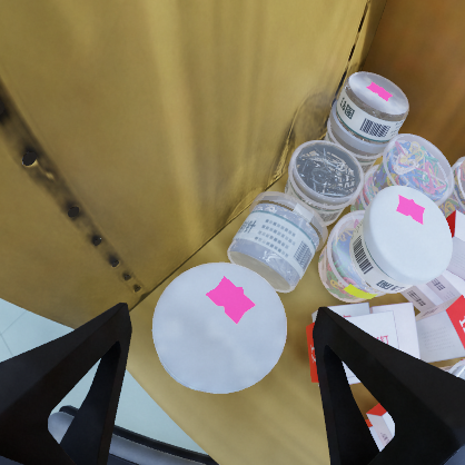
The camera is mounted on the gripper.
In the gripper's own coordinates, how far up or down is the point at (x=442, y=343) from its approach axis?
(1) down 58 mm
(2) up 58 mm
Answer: (1)
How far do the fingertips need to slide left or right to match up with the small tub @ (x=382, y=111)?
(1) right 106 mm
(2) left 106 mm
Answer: (1)
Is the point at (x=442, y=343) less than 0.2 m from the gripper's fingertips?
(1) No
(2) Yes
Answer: (2)
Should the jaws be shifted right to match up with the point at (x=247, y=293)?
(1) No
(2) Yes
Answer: (2)
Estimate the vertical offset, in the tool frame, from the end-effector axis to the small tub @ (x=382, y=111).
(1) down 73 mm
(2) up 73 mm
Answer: (2)
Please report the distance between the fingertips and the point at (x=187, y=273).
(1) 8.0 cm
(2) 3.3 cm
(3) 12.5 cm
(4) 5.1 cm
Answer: (2)
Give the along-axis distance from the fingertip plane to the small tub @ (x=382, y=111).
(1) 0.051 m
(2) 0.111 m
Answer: (2)
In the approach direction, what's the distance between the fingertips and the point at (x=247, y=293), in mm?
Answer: 22 mm
